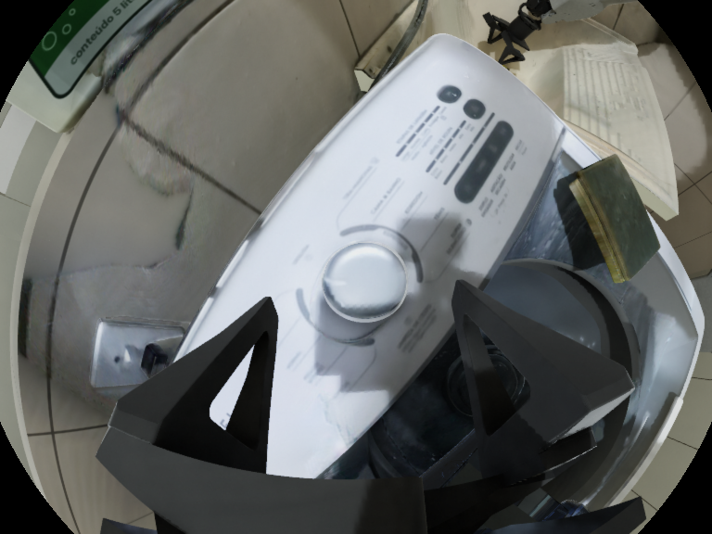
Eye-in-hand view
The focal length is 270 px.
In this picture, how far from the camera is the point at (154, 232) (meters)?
0.196
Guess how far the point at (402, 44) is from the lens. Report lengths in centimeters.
30.8
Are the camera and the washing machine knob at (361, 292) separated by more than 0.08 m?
Yes
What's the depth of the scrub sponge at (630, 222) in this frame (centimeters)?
15.2
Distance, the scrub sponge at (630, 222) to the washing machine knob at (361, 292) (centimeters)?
26.0
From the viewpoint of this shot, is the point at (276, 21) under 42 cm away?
Yes
